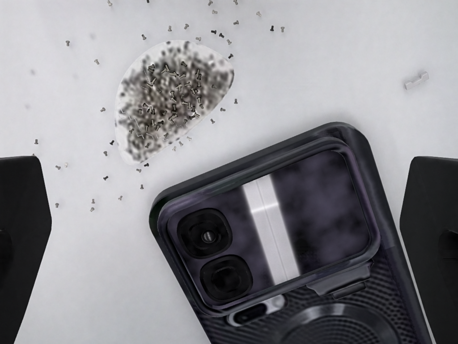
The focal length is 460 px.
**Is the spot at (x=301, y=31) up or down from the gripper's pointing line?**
up

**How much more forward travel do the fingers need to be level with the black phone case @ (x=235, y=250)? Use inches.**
2.3

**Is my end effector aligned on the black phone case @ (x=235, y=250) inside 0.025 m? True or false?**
false

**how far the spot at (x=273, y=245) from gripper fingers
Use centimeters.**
8.2

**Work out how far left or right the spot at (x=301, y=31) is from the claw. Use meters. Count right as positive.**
+0.024

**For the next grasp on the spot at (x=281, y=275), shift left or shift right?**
right

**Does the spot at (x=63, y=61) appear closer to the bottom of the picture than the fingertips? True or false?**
false

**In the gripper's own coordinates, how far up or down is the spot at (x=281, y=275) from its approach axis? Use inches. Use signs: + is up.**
-2.6

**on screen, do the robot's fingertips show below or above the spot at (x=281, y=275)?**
above

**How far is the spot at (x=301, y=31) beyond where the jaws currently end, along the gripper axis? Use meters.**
0.081

